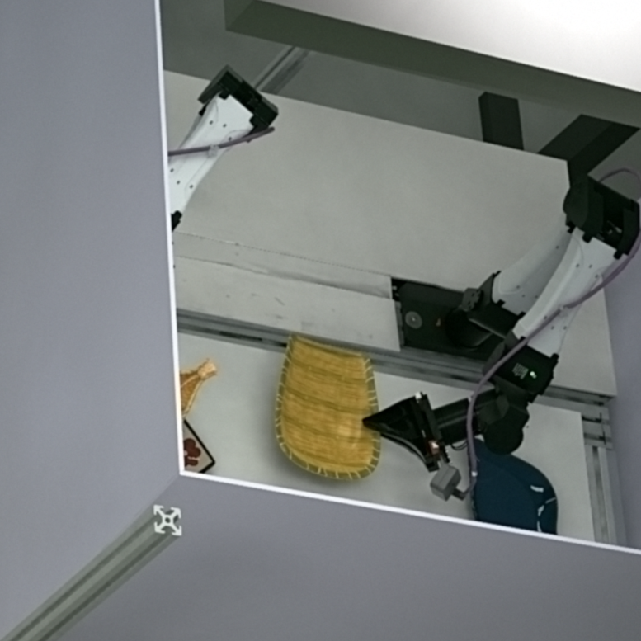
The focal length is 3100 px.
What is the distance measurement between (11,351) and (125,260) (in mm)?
356

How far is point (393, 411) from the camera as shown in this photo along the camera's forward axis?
4418 millimetres

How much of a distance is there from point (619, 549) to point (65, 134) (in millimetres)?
819

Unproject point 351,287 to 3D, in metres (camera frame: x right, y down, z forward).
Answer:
(0.047, -0.049, 4.630)

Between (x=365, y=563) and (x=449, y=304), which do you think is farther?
(x=449, y=304)

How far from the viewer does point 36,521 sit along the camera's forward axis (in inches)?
139.88

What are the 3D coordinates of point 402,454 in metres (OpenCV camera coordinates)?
(0.120, 0.197, 4.532)

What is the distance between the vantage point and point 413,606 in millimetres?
3536

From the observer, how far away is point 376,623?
3.57 metres

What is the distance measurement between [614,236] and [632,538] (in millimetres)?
573

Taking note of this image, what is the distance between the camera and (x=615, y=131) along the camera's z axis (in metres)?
5.59

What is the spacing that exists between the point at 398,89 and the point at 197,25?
1.410 feet

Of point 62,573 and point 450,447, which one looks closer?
point 62,573

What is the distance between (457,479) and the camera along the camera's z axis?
14.324 feet

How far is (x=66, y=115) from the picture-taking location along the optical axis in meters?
3.66

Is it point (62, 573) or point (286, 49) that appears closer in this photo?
point (62, 573)

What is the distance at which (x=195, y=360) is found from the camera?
442.3cm

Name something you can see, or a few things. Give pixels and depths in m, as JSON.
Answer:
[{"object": "yellow container", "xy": [310, 373], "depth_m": 4.428}]
